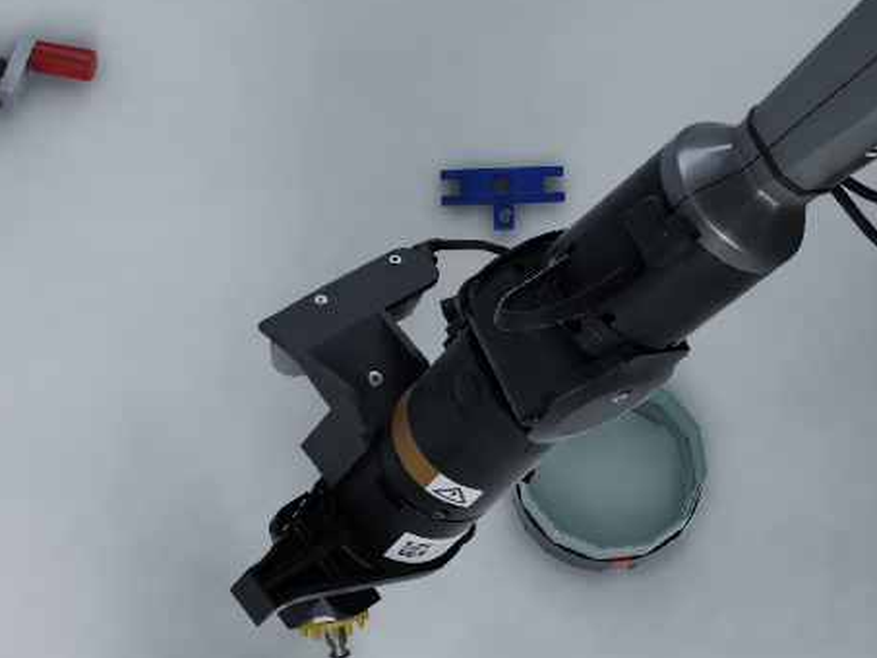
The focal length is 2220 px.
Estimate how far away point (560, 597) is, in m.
1.073
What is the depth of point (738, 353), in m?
1.096
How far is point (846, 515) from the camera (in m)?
1.072
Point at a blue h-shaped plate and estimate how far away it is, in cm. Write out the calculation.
Location: (471, 188)
Edge pixels: (441, 200), (565, 196)
Size in the image = √((565 − 441)² + (200 − 196)²) = 124 px
True size ≈ 6.2 cm
Depth = focal length × true size / size in the image = 2220 × 6.2 / 124 = 111.0 cm
